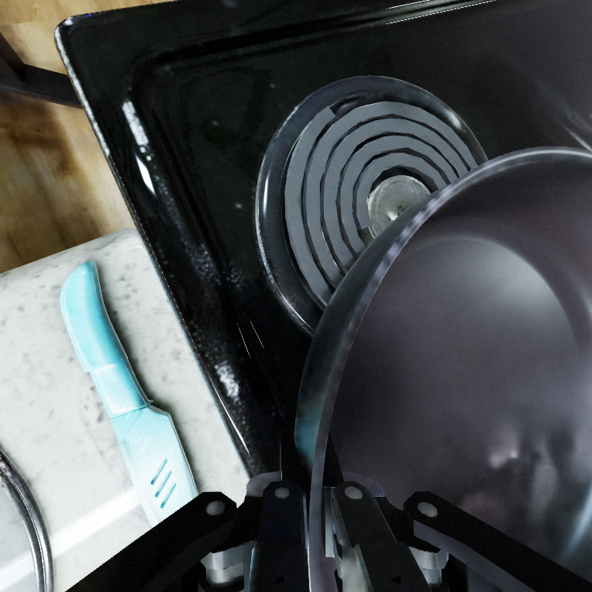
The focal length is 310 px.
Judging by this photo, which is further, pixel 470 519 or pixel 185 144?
pixel 185 144

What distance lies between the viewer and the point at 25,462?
0.186m

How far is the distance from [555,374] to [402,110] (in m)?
0.208

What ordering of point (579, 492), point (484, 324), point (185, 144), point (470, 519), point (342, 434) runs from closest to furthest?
point (470, 519), point (185, 144), point (342, 434), point (484, 324), point (579, 492)

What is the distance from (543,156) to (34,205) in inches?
44.23

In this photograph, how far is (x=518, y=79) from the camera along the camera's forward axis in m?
0.233

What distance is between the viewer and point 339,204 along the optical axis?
176mm

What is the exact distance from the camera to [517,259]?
22.3 cm

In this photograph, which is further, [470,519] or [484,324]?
[484,324]

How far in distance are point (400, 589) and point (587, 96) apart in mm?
384

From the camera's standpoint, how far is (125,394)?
19.1cm

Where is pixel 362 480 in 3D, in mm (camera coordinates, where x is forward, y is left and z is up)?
(120, -21, -56)

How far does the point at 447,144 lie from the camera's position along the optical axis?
199 millimetres

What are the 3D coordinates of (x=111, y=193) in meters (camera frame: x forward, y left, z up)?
(0.883, 0.574, 0.343)

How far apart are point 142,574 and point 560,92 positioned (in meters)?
0.388

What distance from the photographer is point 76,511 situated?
199 millimetres

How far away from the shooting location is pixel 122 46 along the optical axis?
0.403ft

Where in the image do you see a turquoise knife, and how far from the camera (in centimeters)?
[84, 320], 17.5 centimeters
